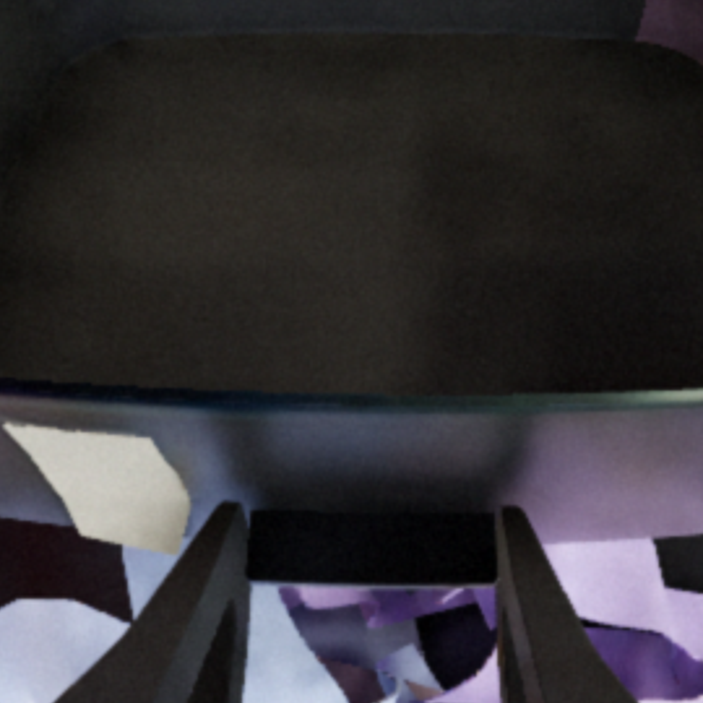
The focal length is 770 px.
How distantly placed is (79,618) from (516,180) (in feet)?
0.708

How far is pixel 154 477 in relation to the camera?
11.4 centimetres

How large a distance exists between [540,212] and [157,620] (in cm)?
13.1

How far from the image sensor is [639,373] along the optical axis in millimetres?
155

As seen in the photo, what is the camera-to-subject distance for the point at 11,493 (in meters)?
0.132

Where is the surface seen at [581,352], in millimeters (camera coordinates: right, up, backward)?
(49, -1, -159)

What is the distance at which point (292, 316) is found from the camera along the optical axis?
0.551 ft

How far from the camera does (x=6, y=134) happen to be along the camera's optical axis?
0.192 meters

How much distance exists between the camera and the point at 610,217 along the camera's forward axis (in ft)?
0.583

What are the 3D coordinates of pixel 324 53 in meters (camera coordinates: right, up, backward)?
(-0.009, 0.087, -0.216)

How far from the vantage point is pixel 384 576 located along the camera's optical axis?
0.389ft

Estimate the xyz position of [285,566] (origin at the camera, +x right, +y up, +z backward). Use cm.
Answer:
(-1.1, -3.4, -12.1)

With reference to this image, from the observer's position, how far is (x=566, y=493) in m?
0.115

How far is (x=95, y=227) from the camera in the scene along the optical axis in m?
0.184

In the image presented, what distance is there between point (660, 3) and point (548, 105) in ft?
0.175

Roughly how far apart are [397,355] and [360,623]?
0.668 ft
